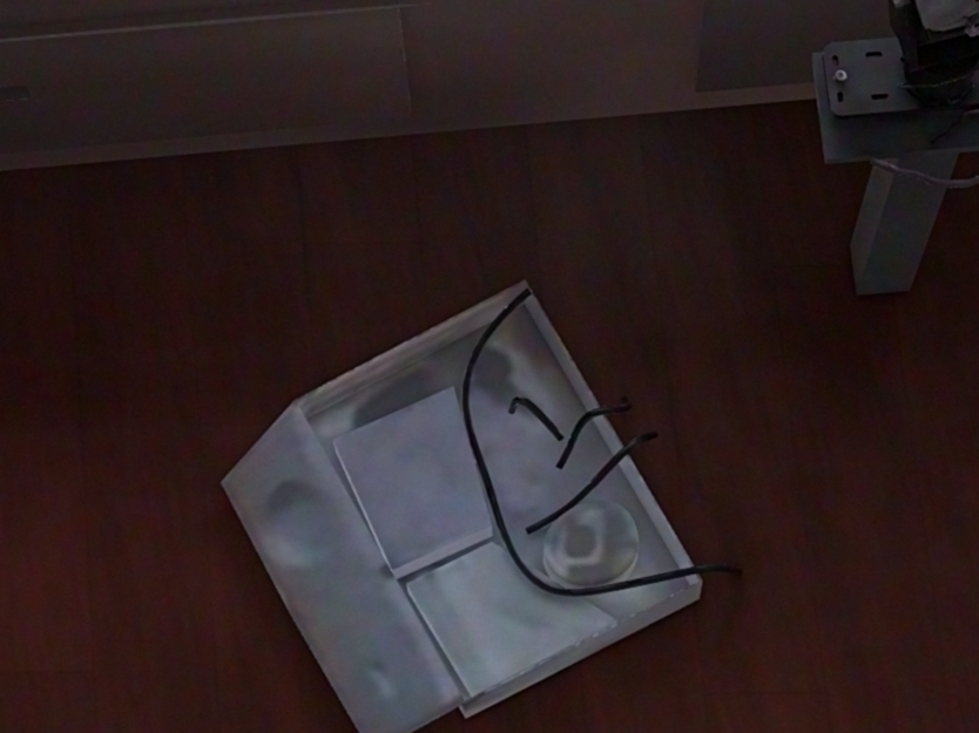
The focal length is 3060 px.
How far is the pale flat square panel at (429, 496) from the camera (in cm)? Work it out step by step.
True size ≈ 15.0 cm
Edge pixels: (392, 413), (451, 544)
Size in pixels = √((451 - 392)² + (544 - 413)²) = 144 px
Distance = focal length × true size / size in pixels = 3060 × 15.0 / 144 = 318.8 cm
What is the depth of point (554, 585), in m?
3.06
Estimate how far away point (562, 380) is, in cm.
315.9
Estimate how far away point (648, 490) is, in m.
3.06
